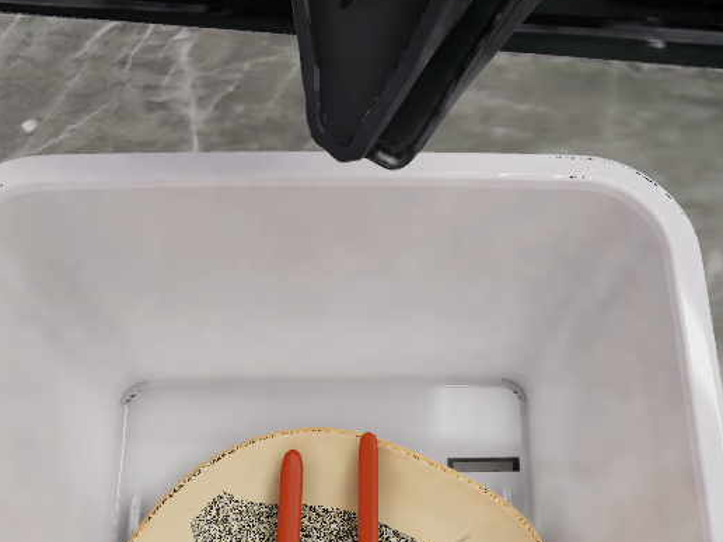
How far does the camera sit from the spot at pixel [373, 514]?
About 19.5 in from the camera.

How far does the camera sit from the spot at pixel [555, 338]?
About 20.5 in from the camera.

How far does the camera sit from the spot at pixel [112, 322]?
About 20.4 in from the camera.

